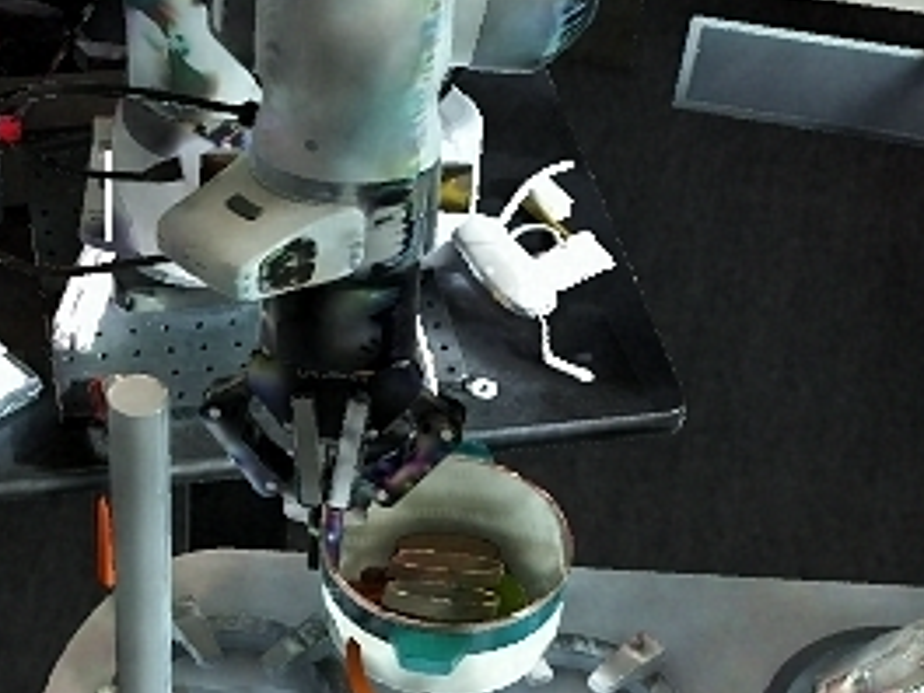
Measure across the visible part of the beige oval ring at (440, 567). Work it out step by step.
True size ≈ 5.7 cm
Endpoints: (388, 562), (501, 573)
Size in the image = √((501 - 388)² + (573 - 562)²) = 114 px
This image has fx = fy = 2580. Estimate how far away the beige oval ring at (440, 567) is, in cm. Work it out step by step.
Depth = focal length × true size / size in the image = 2580 × 5.7 / 114 = 129.0 cm
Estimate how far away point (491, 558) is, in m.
1.325
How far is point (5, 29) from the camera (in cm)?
222.8
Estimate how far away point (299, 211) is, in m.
1.142
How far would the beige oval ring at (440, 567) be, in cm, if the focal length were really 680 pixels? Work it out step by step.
Depth = focal length × true size / size in the image = 680 × 5.7 / 114 = 34.0 cm
